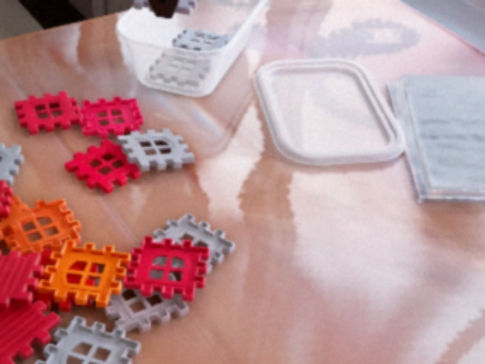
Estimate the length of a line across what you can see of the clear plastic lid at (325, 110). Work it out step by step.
Actual size ≈ 11.2 cm
Opposite edges: (265, 114), (388, 107)
Size in pixels = sqrt((388 - 265)^2 + (114 - 107)^2) = 123 px
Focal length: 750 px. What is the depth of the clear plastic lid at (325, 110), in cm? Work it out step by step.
Depth = focal length * actual size / size in pixels = 750 * 11.2 / 123 = 68.3 cm
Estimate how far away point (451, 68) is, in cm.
74.8
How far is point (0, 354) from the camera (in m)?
0.465
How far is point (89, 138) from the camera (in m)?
0.645
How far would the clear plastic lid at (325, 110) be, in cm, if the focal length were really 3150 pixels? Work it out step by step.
Depth = focal length * actual size / size in pixels = 3150 * 11.2 / 123 = 286.8 cm
